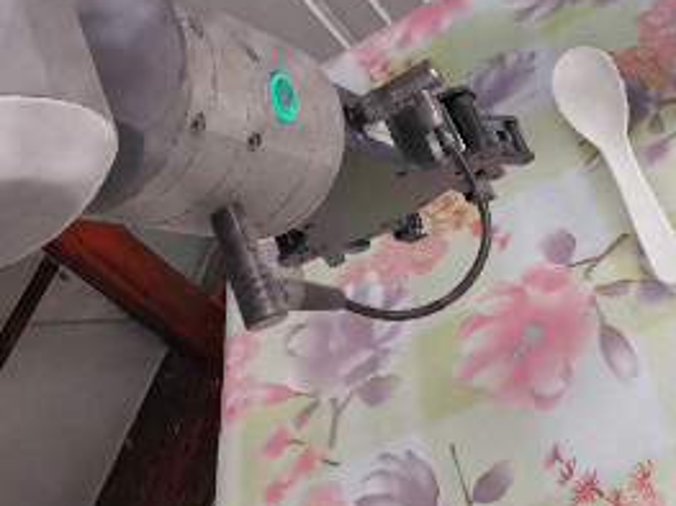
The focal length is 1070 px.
> From the camera's point of view, is the white spoon seen at (597, 109) more than 140 centimeters away? Write 1 for yes and 0 for no.
0
> From the camera's point of view, is the spot at pixel (649, 160) more than 30 centimeters away? Write 1 for yes and 0 for no.
1
> From the camera's point of view, is the spot at pixel (230, 389) more than 90 centimeters away? Write 1 for yes and 0 for no.
0
> From the camera's point of view, is the spot at pixel (237, 324) more than 40 centimeters away? Write 1 for yes and 0 for no.
1
> From the camera's point of view, is the spot at pixel (463, 142) more than 20 centimeters away? Write 1 for yes and 0 for no.
1
> From the camera's point of view, is the spot at pixel (422, 44) more than 140 centimeters away? Write 1 for yes and 0 for no.
0
> Estimate how far from the lens the spot at pixel (307, 175) is. I need it in centimetres. Number only.
27.7
